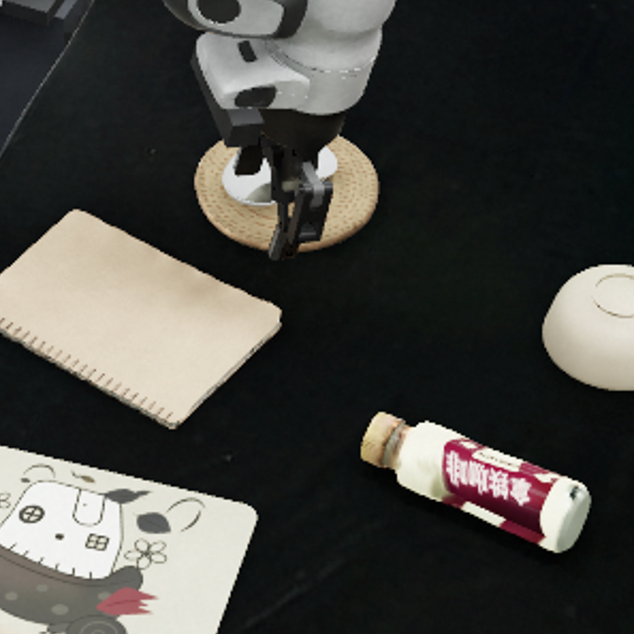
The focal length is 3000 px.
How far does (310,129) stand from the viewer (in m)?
2.283

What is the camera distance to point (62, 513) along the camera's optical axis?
2293mm

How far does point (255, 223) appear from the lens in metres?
2.522

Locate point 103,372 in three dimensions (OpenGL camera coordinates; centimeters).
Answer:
(-17.1, -4.4, -239.2)

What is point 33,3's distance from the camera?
270.6cm

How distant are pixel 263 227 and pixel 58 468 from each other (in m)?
0.315

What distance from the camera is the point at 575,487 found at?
7.452 ft

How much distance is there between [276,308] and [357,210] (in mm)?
143

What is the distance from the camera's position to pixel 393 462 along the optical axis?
231.4 centimetres

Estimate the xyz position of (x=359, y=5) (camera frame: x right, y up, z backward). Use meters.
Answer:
(0.031, 0.227, -2.178)

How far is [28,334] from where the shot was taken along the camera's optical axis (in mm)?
2418

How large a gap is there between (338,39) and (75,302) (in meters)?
0.375

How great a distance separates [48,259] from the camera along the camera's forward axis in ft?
8.138

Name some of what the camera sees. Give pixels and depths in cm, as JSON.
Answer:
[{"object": "beige notebook", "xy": [88, 302], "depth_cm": 244.7}, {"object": "latte bottle", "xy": [549, 519], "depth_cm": 226.1}]
